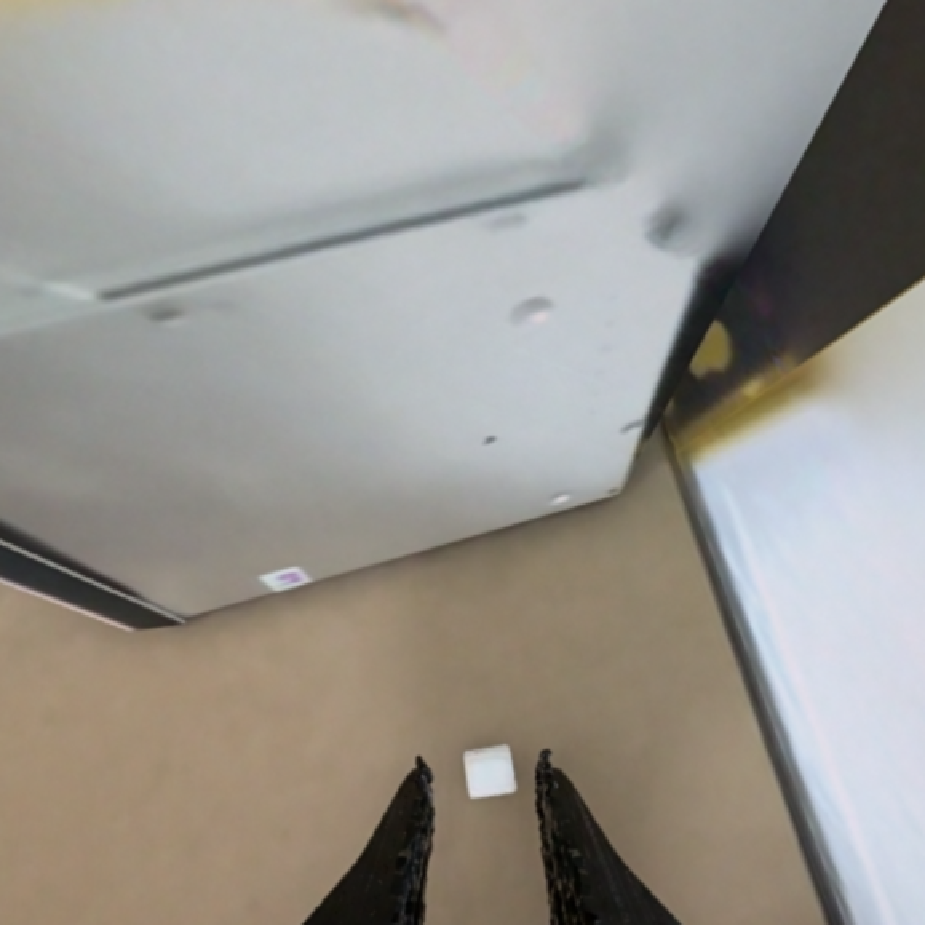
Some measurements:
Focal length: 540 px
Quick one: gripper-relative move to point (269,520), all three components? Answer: 4.7 centimeters left; 6.1 centimeters up; 1.0 centimeters forward
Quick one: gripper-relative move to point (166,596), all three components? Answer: 8.0 centimeters left; 3.6 centimeters up; 2.1 centimeters forward
